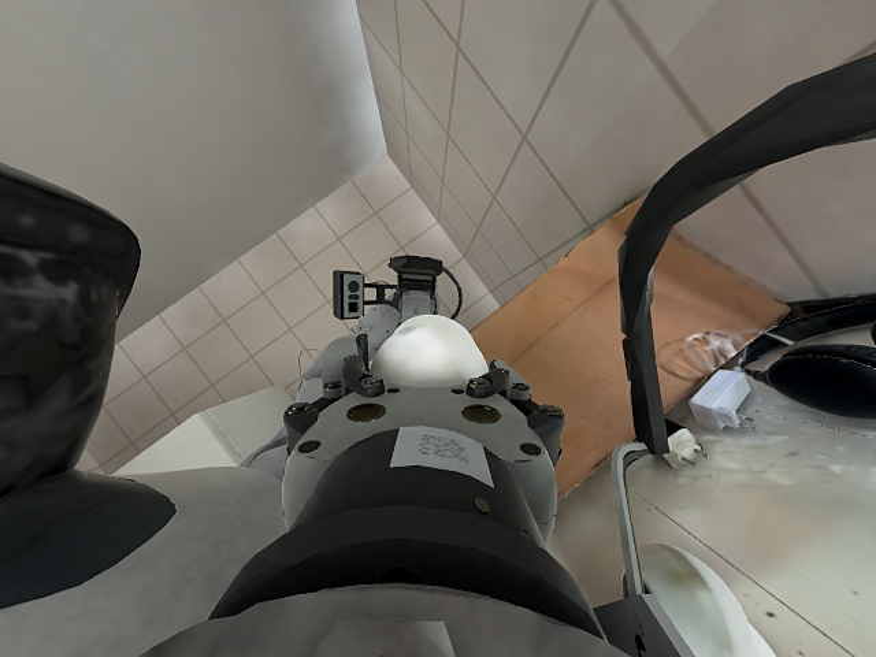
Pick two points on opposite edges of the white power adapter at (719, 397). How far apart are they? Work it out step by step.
Real span: about 7.9 cm
Edges: (715, 373), (724, 425)
Apparent span = sqrt((724 - 715)^2 + (425 - 373)^2) = 53 px
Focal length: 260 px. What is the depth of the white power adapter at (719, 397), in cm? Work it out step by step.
Depth = focal length * real span / apparent span = 260 * 7.9 / 53 = 38.8 cm
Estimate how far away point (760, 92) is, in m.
0.361
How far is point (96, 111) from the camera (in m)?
0.857
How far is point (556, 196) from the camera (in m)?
0.798
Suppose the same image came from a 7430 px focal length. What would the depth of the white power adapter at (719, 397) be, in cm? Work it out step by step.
Depth = focal length * real span / apparent span = 7430 * 7.9 / 53 = 1107.5 cm
